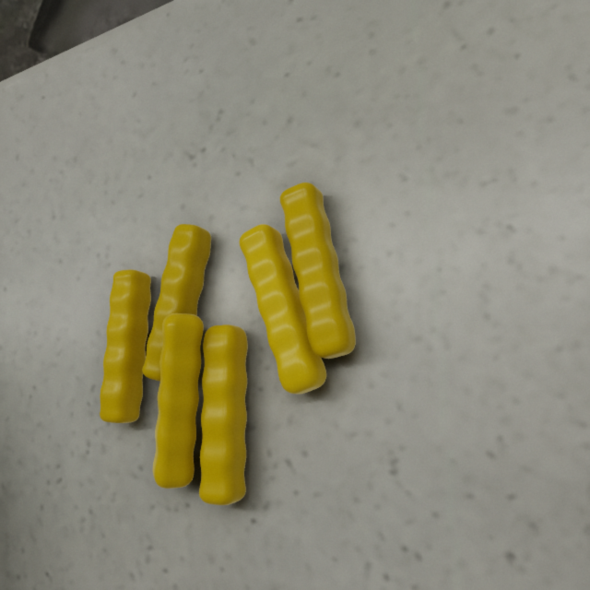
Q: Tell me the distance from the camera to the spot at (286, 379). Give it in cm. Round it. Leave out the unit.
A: 14
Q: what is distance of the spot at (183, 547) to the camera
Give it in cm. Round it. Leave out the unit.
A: 16
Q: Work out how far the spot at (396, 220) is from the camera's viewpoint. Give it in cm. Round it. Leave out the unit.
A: 15
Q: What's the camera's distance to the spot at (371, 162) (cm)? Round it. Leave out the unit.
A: 16
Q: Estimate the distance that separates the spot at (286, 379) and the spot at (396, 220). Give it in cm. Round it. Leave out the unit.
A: 6
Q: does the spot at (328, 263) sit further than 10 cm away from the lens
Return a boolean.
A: true
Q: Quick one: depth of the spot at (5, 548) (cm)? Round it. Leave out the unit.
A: 20
